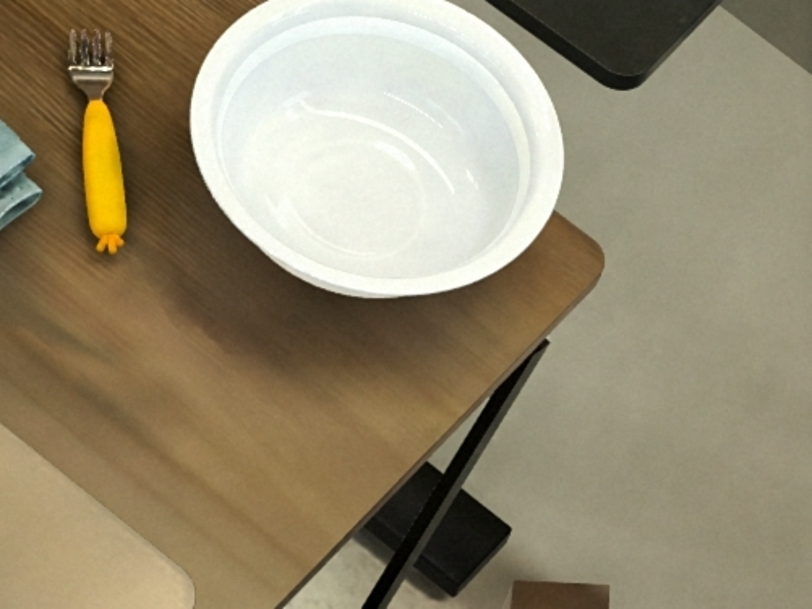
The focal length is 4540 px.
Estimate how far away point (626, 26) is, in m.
2.634
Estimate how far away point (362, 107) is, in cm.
260.2
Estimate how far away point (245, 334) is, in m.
2.516
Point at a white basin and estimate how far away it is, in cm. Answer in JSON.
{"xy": [323, 86], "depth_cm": 259.7}
